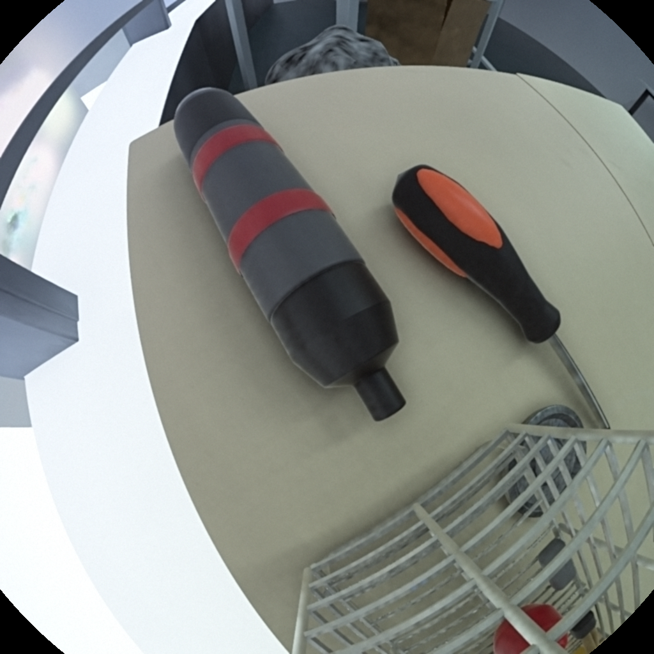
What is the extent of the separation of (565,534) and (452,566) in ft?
0.240

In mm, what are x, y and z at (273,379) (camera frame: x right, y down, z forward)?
(-21, 21, 110)

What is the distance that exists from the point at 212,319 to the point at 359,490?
0.304ft

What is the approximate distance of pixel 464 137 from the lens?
145 millimetres

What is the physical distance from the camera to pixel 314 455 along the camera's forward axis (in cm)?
10.4

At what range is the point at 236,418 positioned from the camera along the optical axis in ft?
0.350

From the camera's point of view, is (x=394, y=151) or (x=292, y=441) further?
(x=394, y=151)

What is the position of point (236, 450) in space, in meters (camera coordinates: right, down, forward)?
(-0.036, 0.049, 0.104)

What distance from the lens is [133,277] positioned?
0.398 ft

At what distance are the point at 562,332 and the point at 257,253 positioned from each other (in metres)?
0.149

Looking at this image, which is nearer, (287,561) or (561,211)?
(287,561)

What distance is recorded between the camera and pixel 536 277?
0.122 meters

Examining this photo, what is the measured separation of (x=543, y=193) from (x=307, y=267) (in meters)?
0.172

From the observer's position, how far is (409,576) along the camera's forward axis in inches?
3.52

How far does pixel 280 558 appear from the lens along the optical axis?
3.63 inches

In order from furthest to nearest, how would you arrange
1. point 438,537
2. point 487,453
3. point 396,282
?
point 396,282 > point 487,453 > point 438,537

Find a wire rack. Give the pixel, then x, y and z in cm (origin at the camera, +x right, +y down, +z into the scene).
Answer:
(481, 577), at (2.7, 4.4, 3.1)

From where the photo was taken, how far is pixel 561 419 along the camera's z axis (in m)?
0.101
